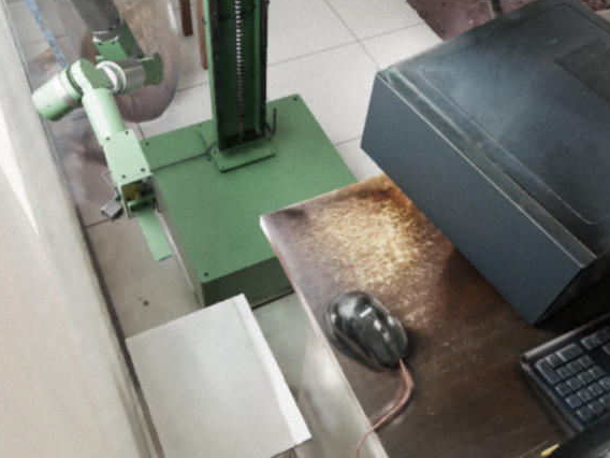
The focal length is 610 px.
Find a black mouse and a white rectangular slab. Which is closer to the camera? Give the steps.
Black mouse: at (379, 341), depth ~ 83.0 cm
White rectangular slab: at (201, 357), depth ~ 115.1 cm
Depths: 83.0 < 115.1
Closer to the camera: black mouse
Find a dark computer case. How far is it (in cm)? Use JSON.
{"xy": [580, 104], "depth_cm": 91.1}
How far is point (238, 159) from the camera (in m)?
1.692
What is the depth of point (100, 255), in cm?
179.3
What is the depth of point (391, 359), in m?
0.832
